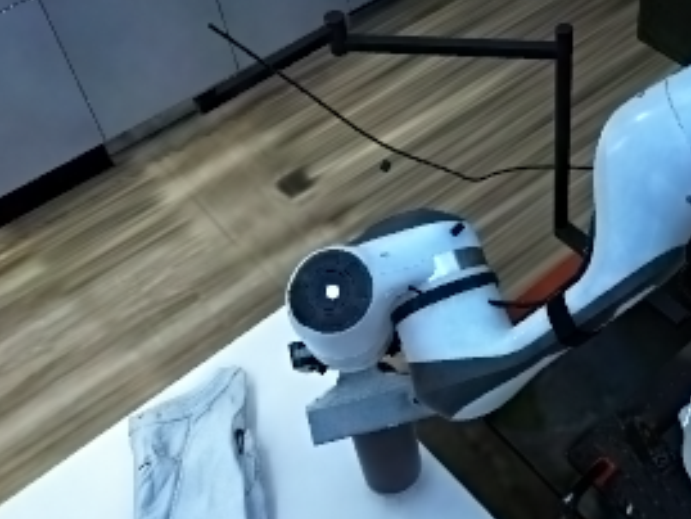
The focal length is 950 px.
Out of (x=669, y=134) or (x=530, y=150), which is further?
(x=530, y=150)

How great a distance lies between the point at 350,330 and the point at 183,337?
1.80 metres

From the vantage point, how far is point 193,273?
2646 millimetres

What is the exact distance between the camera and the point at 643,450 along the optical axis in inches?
51.53

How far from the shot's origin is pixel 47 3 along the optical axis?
2.48 m

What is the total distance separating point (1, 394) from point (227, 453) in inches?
51.24

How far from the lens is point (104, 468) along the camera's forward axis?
148.8cm

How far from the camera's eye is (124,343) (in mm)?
2537

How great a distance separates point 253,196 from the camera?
279.3 cm

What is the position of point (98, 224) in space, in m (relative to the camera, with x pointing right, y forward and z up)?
(-0.699, 2.816, 0.106)

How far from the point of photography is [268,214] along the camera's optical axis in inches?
107.85

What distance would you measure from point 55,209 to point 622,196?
7.922ft

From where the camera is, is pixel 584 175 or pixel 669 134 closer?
pixel 669 134

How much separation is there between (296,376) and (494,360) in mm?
785

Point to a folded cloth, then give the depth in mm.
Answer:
[175,463], 1396 mm

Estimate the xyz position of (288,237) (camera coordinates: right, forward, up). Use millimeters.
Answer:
(-152, 2673, 65)

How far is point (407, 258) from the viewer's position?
2.621 feet
